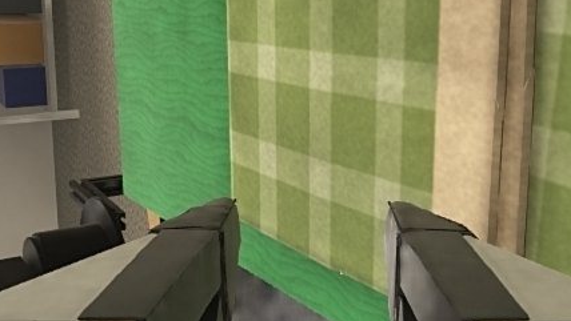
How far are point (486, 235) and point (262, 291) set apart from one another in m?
0.342

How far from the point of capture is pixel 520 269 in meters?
0.110

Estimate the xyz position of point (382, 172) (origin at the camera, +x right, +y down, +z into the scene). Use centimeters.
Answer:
(3.3, 0.4, 25.9)

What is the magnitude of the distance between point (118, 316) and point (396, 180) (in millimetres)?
173

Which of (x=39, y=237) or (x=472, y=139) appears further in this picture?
(x=39, y=237)

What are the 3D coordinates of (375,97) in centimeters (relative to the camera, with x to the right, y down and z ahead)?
(3.0, -2.1, 25.7)

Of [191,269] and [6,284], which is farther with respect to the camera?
[6,284]

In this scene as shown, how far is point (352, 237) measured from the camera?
0.912 ft

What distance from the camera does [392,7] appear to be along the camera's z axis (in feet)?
0.802

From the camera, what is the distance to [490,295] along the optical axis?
0.313 feet

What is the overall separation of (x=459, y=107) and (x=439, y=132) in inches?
0.47

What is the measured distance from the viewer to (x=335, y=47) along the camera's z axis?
27.3 cm

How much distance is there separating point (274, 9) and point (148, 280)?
0.709ft

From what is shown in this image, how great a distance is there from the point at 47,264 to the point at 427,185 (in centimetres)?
58.8

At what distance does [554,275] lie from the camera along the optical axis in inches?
4.18

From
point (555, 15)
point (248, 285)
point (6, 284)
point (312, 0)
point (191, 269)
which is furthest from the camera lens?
point (6, 284)

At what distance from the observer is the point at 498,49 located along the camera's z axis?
0.686 feet

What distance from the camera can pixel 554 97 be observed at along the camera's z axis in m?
0.205

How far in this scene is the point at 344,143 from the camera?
0.903 feet

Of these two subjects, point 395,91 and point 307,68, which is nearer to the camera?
point 395,91

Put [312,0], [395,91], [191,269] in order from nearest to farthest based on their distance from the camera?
[191,269], [395,91], [312,0]

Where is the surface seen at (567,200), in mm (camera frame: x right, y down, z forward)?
(76, 11, 204)

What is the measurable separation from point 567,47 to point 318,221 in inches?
4.97
